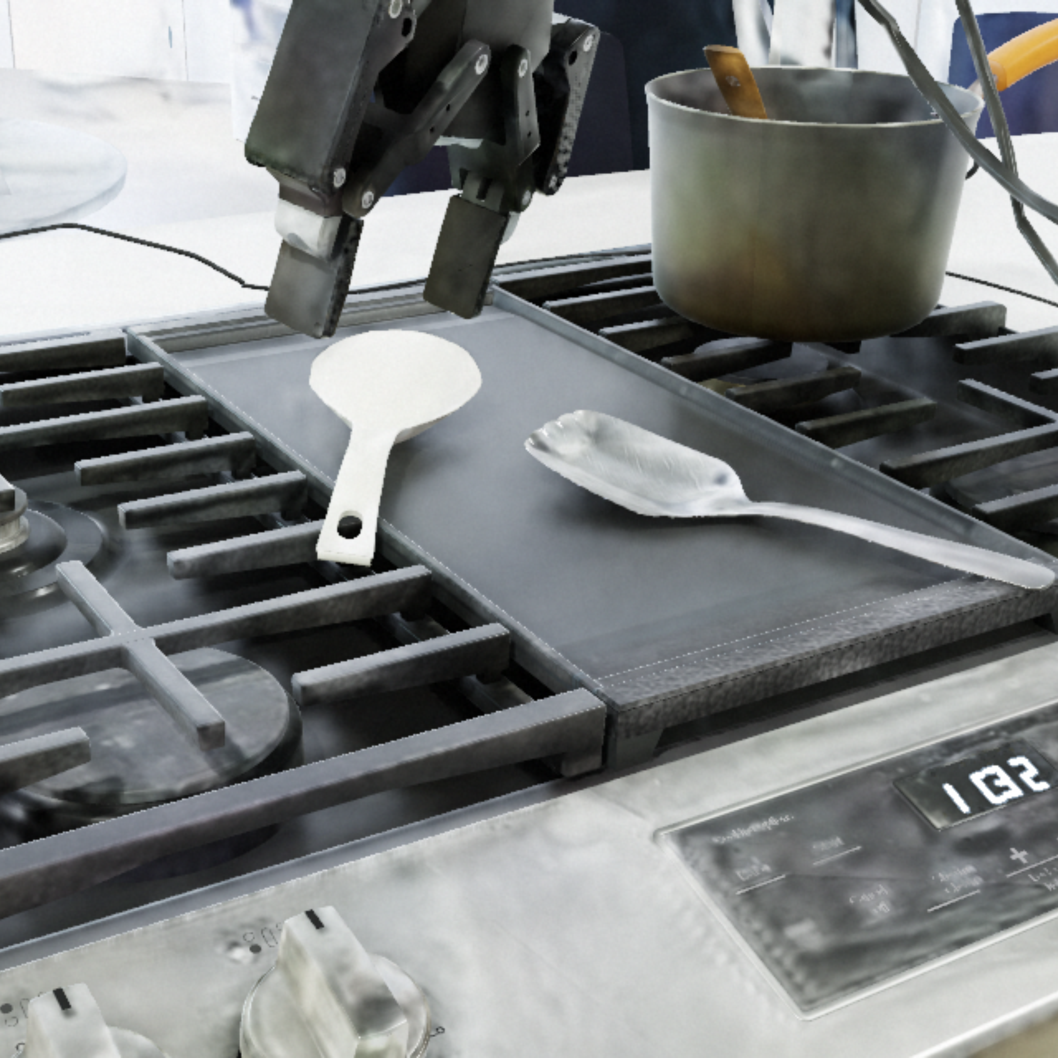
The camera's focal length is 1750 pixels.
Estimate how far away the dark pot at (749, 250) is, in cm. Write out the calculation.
Real size ≈ 17.1 cm
Edges: (651, 204), (960, 204)
Apparent size = 960 − 651 = 309 px
Depth = focal length × real size / apparent size = 1750 × 17.1 / 309 = 96.8 cm
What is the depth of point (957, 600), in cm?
68.1
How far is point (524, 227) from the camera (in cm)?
138.8
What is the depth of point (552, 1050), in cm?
49.9
